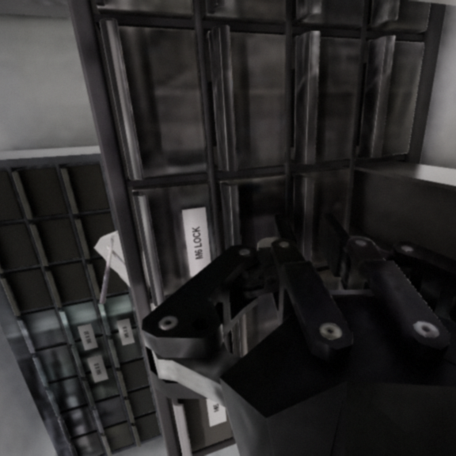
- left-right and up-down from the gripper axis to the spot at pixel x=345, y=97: Right by 0.9 in, then up by 2.9 in.
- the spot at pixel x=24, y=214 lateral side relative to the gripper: Left.
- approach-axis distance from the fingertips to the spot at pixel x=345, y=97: 0.9 in.
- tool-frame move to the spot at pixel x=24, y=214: Left by 11.3 in, then down by 1.8 in, then forward by 5.8 in.
